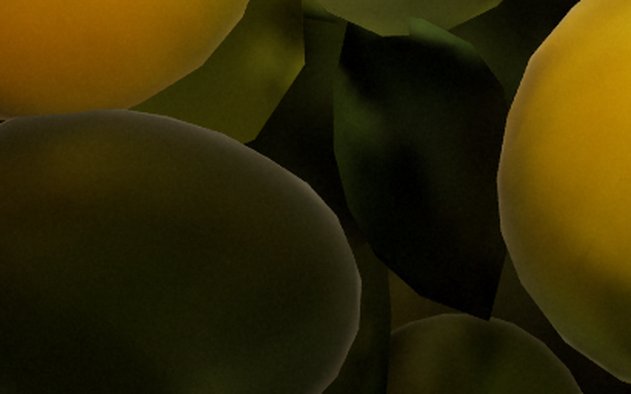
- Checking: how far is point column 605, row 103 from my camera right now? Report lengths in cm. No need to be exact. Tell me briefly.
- The camera is separated from point column 605, row 103 by 14 cm.
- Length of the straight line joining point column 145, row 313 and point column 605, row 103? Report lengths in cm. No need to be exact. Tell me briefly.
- Measured in 3D, the distance from point column 145, row 313 to point column 605, row 103 is 6 cm.
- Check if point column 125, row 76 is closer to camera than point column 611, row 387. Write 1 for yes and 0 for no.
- 1
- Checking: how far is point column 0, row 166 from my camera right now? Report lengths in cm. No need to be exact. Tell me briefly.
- The z-distance from the camera to point column 0, row 166 is 15 cm.
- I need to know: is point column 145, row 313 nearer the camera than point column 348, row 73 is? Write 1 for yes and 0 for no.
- 1
